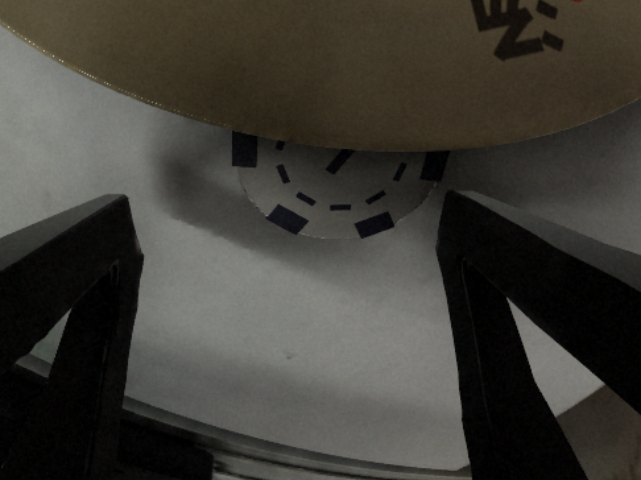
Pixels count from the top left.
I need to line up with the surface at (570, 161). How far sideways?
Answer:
right by 0.060 meters
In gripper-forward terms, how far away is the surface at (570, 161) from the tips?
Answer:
~0.008 meters
